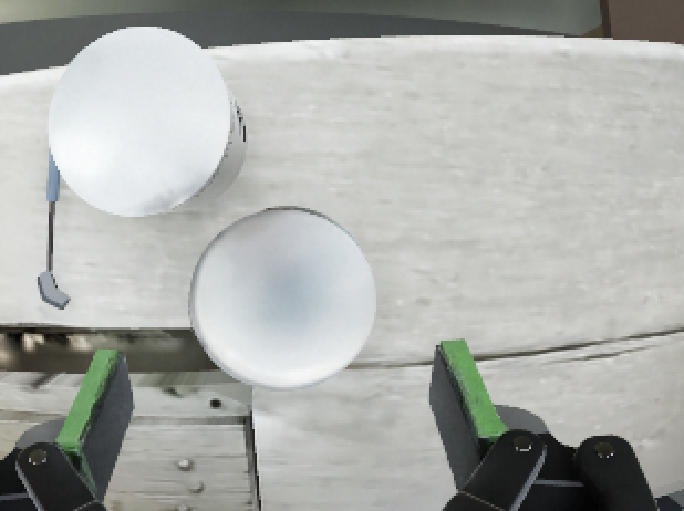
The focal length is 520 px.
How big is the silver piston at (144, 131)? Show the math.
Physical span ~ 7.1 cm
Endpoints: (99, 39), (184, 210)
Apparent span = sqrt((184 - 99)**2 + (210 - 39)**2) = 191 px
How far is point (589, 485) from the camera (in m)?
0.082
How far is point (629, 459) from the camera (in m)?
0.083
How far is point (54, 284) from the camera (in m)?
0.249
